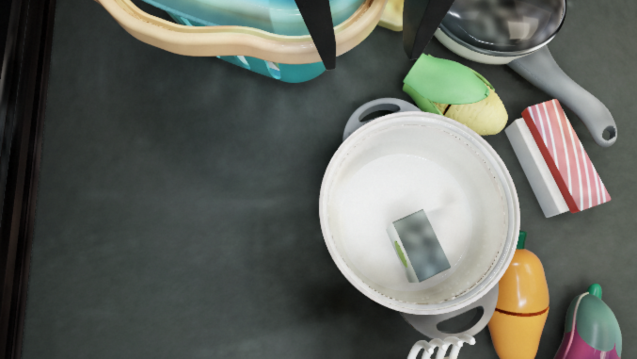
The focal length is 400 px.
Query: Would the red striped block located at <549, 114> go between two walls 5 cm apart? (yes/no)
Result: Yes
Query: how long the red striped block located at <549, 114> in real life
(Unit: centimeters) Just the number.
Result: 7.7
